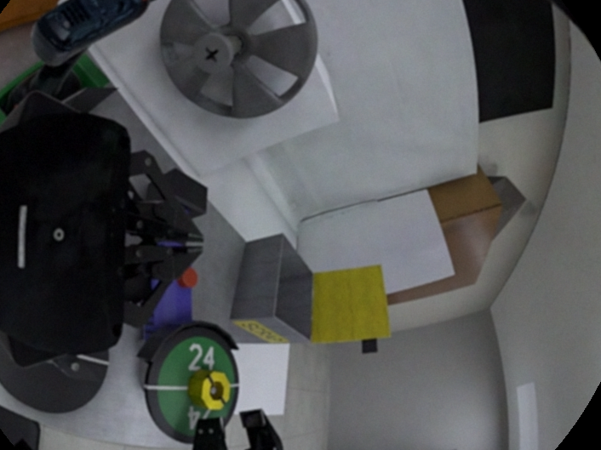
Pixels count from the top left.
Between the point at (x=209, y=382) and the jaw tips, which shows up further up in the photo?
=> The jaw tips
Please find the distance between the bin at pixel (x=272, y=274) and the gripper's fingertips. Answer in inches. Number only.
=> 11.7
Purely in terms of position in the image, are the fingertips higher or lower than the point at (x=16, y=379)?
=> Higher
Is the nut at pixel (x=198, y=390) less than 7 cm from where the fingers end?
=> No
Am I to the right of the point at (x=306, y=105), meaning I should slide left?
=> No
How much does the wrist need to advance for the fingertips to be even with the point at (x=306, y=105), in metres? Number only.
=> 0.294
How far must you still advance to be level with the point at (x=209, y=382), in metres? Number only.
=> 0.032
